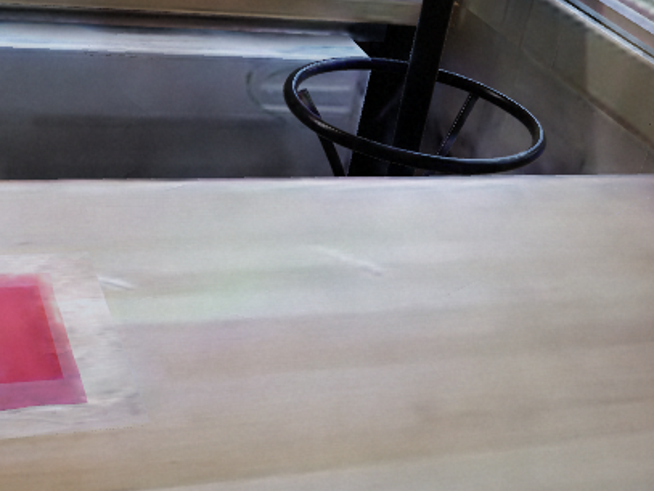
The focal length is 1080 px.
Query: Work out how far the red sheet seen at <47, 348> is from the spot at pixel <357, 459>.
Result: 0.220 m
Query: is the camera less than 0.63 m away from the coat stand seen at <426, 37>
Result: no
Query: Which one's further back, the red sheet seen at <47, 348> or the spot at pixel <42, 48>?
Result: the spot at pixel <42, 48>
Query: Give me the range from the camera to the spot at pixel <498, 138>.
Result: 1.594 m
